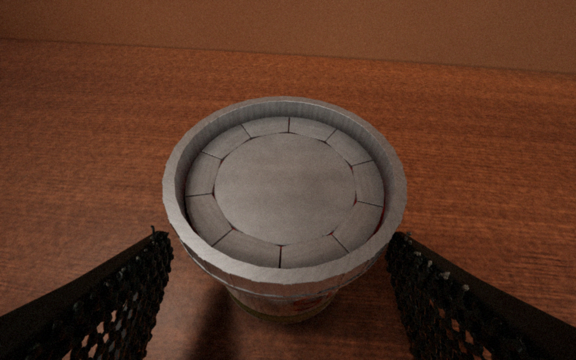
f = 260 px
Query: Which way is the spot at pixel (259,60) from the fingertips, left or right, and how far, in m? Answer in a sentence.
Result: In the left-right direction, the spot at pixel (259,60) is displaced from the claw by 0.021 m to the left.
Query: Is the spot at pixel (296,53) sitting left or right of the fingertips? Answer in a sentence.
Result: With respect to the fingers, the spot at pixel (296,53) is located on the right.
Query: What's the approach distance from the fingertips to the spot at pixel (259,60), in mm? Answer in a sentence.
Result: Moving straight along its axis, the tool tip reaches the level of the spot at pixel (259,60) after 222 mm.
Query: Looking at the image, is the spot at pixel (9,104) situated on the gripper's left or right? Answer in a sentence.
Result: The spot at pixel (9,104) lies to the gripper's left.
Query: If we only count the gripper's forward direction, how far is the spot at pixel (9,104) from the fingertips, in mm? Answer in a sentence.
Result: The forward offset of the spot at pixel (9,104) from the gripper's fingertips along the gripper's axis is 146 mm.
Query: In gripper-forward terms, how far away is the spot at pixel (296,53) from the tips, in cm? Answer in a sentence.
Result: Only counting the approach direction, the spot at pixel (296,53) is forward of the fingertip plane by 23.2 cm.
